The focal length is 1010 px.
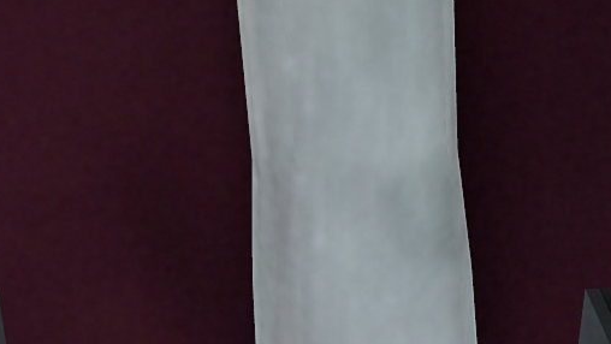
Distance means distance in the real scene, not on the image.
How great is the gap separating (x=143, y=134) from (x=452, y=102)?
45mm

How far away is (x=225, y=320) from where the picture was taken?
15.6 centimetres

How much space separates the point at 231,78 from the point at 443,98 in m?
0.033

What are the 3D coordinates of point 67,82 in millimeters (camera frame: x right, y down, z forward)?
(-33, -12, 140)

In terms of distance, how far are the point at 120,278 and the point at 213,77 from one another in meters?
0.035

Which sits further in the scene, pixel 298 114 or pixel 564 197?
pixel 564 197

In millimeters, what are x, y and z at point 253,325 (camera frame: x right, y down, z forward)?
(-8, 24, 156)

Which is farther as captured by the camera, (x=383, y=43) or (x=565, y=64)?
(x=565, y=64)

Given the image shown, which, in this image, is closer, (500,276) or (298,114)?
(298,114)

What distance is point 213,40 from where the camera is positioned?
0.137 m

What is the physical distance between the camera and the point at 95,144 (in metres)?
0.144

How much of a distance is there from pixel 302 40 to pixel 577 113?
1.88 inches

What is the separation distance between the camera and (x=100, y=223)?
149 mm

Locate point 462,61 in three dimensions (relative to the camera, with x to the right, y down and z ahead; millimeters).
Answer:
(21, -15, 138)

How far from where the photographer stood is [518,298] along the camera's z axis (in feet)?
0.501

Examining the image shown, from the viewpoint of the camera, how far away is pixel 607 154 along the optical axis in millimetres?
143

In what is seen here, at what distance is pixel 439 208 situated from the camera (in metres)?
0.124

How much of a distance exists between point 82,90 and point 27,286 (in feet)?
0.110

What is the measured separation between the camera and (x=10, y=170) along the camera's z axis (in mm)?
146

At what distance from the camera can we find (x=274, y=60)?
116 mm
